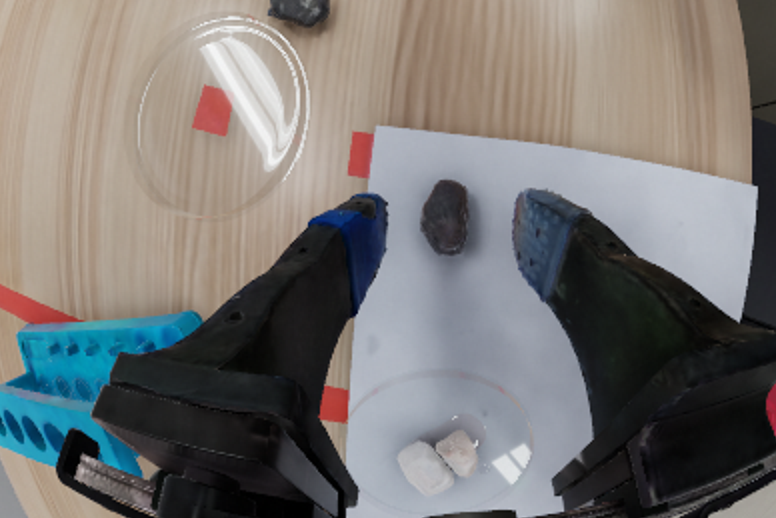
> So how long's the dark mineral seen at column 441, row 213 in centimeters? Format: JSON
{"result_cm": 2.9}
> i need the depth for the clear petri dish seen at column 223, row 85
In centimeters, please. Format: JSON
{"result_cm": 15.8}
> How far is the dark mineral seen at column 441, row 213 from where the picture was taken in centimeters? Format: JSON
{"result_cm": 13.9}
